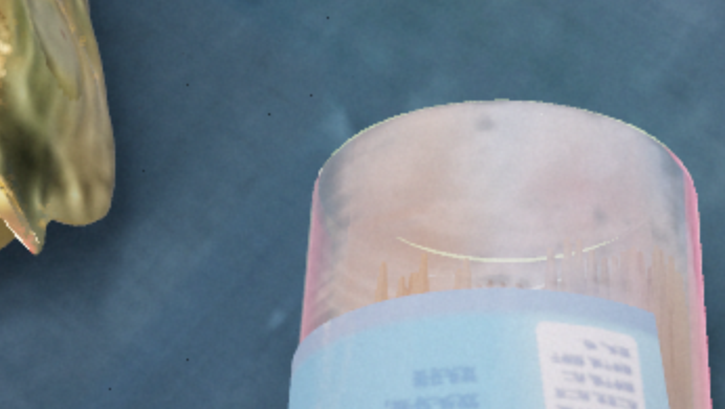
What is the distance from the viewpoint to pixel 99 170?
23.4 cm

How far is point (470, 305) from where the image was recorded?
0.576ft

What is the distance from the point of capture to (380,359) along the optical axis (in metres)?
0.177

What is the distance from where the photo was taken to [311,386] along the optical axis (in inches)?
7.30

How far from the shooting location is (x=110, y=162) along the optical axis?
9.37 inches

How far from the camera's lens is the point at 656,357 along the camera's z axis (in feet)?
0.583

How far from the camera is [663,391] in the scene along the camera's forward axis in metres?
0.177

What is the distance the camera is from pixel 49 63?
0.727 feet

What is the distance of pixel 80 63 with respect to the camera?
0.774 feet
